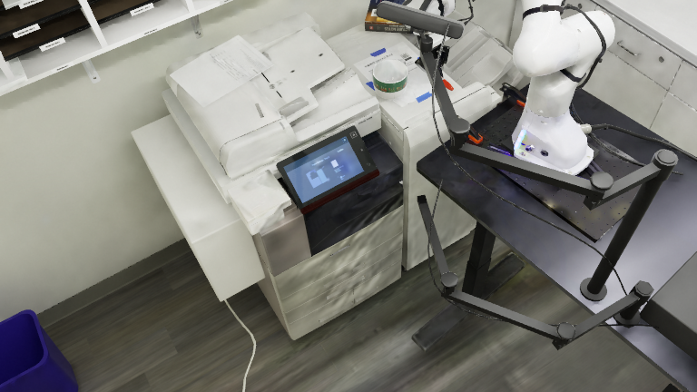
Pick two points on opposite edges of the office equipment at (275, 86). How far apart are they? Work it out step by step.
Actual size ≈ 52.0 cm
Edges: (195, 125), (339, 56)
Size in pixels = √((339 − 195)² + (125 − 56)²) = 160 px
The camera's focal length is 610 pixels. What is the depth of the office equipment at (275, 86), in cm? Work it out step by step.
Distance from the camera = focal length × actual size ÷ size in pixels = 610 × 52.0 ÷ 160 = 198.2 cm
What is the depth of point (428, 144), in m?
2.05
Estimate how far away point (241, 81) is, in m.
1.94
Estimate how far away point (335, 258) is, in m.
2.20
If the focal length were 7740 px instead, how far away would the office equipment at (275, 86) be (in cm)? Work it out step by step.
Distance from the camera = focal length × actual size ÷ size in pixels = 7740 × 52.0 ÷ 160 = 2515.5 cm
